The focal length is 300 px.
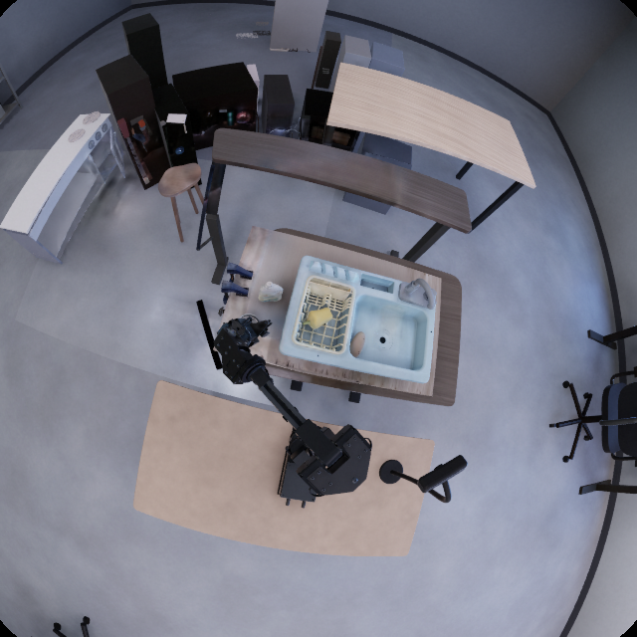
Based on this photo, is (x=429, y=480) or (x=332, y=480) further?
(x=429, y=480)

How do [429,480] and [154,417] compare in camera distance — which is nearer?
[429,480]

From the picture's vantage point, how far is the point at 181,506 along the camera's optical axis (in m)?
0.626

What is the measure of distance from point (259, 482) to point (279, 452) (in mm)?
97

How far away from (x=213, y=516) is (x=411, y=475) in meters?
0.556

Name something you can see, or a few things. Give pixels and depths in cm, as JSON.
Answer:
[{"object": "long white cabinet", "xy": [44, 218], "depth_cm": 108.4}, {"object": "yellow dish rack", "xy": [315, 282], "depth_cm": 77.4}, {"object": "blue toy sink", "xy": [404, 351], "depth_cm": 80.9}, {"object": "stool", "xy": [178, 174], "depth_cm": 118.4}]

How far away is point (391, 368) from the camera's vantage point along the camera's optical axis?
730mm

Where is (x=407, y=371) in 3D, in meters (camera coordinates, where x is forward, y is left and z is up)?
(0.736, -0.226, -0.135)

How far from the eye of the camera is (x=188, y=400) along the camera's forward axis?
0.710 meters

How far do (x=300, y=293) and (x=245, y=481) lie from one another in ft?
1.646

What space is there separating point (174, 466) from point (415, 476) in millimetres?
663

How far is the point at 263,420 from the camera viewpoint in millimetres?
733

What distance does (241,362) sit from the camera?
1.494 feet

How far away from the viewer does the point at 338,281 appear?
768mm

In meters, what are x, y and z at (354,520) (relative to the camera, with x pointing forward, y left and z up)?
(0.697, -0.099, -0.551)

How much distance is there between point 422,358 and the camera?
764 millimetres

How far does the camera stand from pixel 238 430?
0.714 metres

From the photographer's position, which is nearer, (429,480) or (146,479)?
(429,480)
